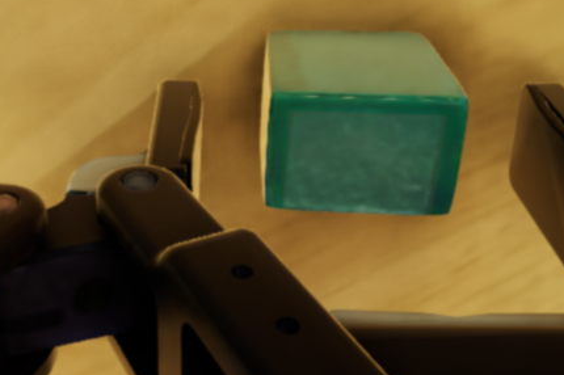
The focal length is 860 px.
Does the green block fit in 2in of space side to side? (Y/N)
=> Y
Give me the range from the camera to the green block. In inches, please.
=> 5.8in or so.
